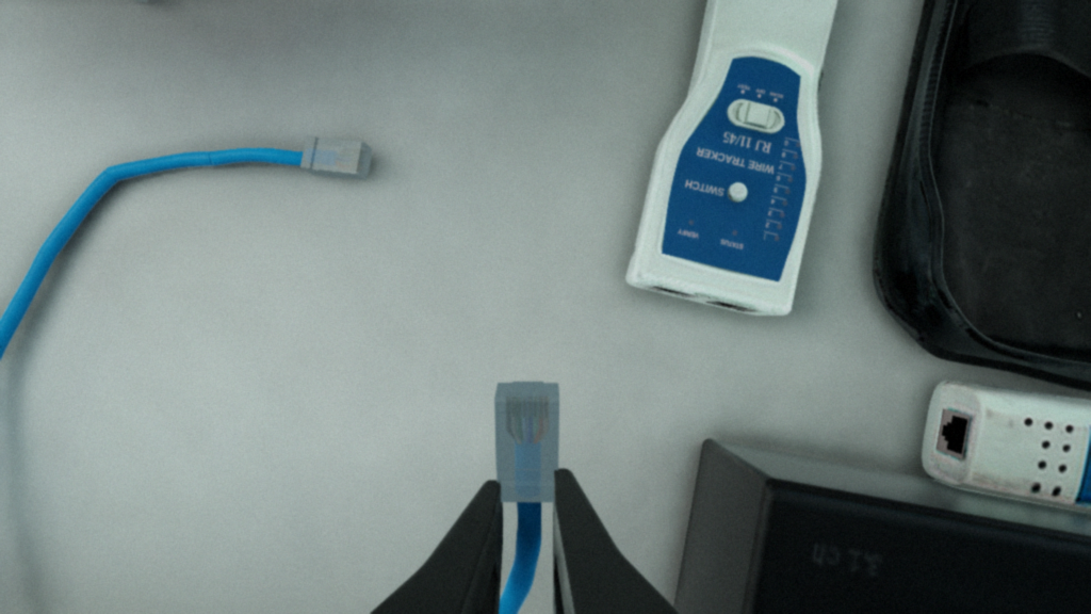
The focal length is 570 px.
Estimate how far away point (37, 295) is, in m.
0.20
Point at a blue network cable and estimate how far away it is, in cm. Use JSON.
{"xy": [51, 252], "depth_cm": 19.9}
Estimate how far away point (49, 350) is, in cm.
20.5
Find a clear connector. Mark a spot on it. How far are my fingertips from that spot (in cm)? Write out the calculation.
Where the fingertips would meet: at (527, 498), depth ≈ 11.4 cm
Clear connector: at (530, 469), depth ≈ 10.7 cm
Ahead = object depth - fingertip depth = 10.7 - 11.4 = -0.7 cm
Right of the fingertips ≈ 0.1 cm
Down from the fingertips ≈ -0.8 cm
Straight-line distance = sqrt(ahead^2 + right^2 + down^2) = sqrt((-0.7)^2 + 0.1^2 + (-0.8)^2) = 1.1 cm
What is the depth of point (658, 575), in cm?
21.2
